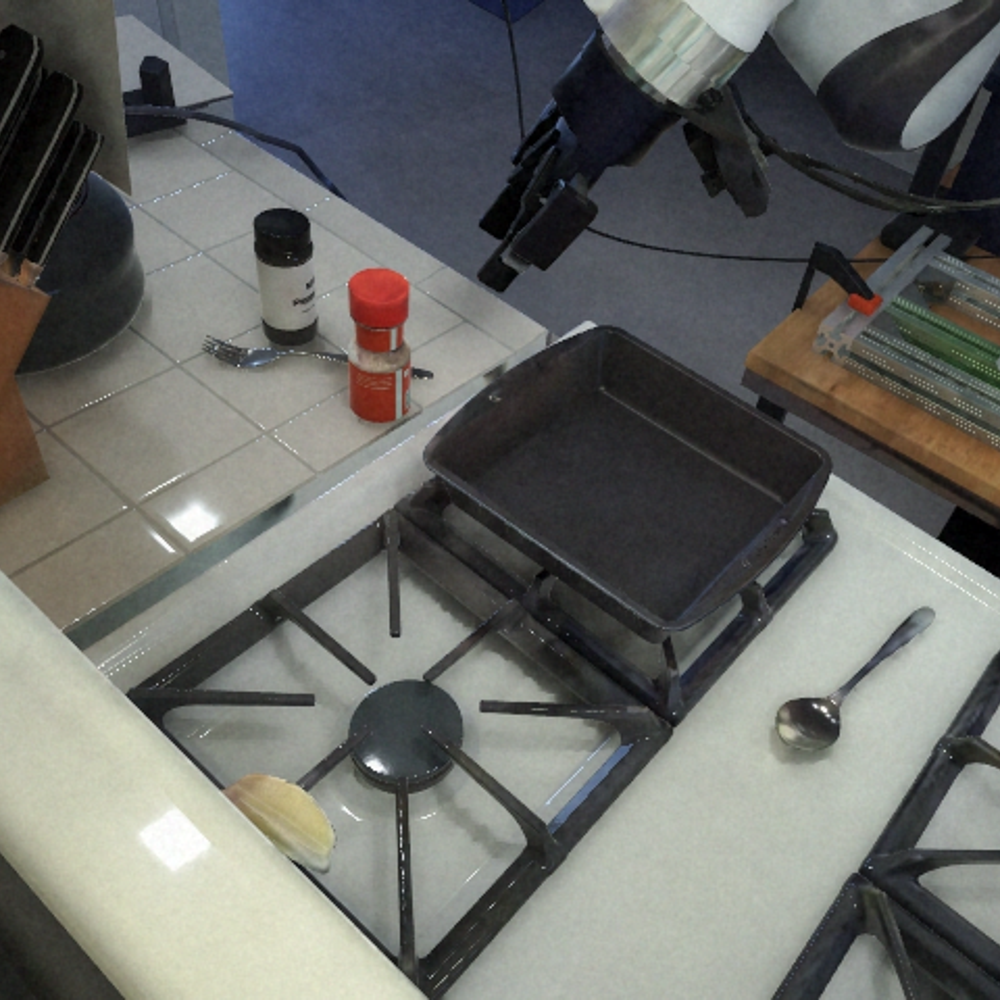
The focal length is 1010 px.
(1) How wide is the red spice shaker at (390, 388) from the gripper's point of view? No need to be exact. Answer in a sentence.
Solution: The true width of the red spice shaker at (390, 388) is 5 cm.
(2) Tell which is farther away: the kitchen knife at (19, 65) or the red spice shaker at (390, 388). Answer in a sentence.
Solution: Comparing the red spice shaker at (390, 388) and the kitchen knife at (19, 65), the more distant object is the red spice shaker.
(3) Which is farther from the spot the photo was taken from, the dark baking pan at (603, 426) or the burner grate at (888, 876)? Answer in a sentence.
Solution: Between the dark baking pan at (603, 426) and the burner grate at (888, 876), the object deeper in the scene is the dark baking pan.
